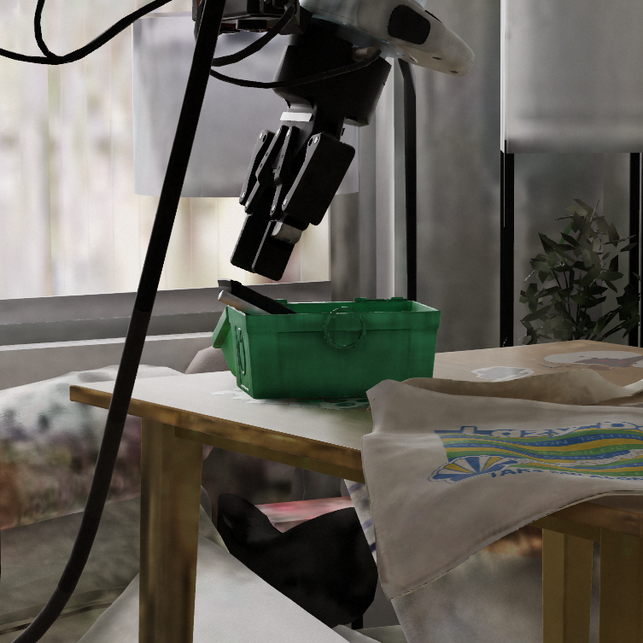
From the camera, how far is the green lunchbox at 322,358?
Options: 1.5 m | 2.8 m | 5.1 m
Answer:
1.5 m
Okay, the tote bag at 475,439 versus the spot at pixel 592,376: which one's closer to the camera?
Options: the tote bag at 475,439 | the spot at pixel 592,376
Answer:
the tote bag at 475,439
How far off is the spot at pixel 343,11 from whoever took this picture?
Options: 3.2 m | 1.5 m
Answer:
1.5 m
Camera distance of the spot at pixel 219,612?
Options: 1.5 m | 2.7 m | 0.8 m
Answer:
2.7 m
